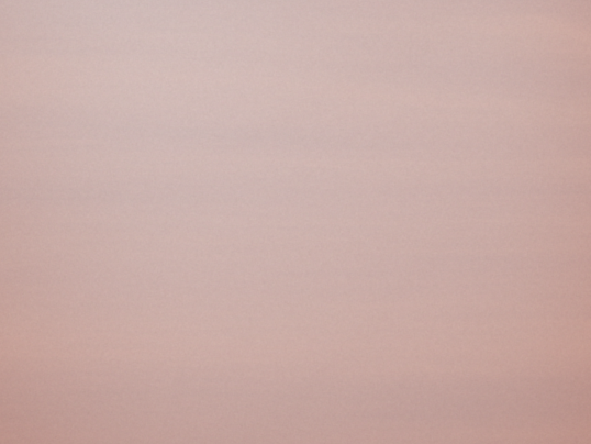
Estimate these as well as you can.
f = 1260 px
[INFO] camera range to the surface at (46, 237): 0.24 m.
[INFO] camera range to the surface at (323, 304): 0.23 m.
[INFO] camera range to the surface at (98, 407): 0.21 m.
